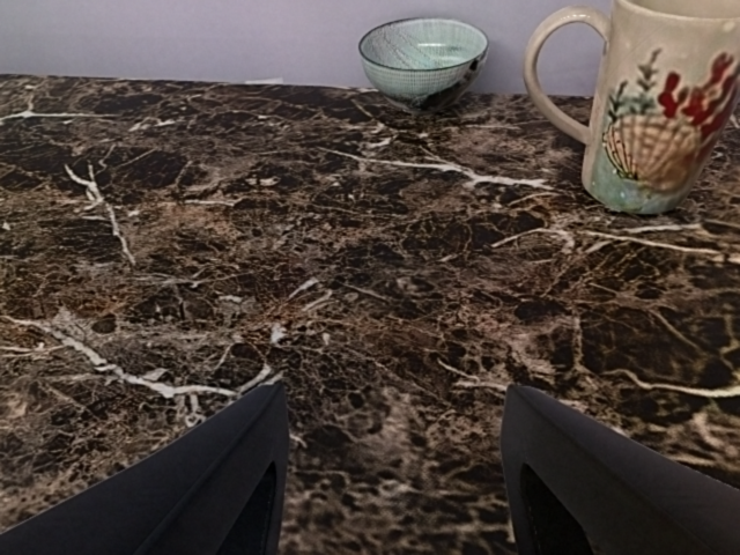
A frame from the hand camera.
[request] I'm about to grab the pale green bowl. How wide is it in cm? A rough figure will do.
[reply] Approx. 11 cm
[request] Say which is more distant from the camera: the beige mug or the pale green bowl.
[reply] The pale green bowl
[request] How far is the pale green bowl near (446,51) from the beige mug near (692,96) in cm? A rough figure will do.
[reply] Approx. 27 cm
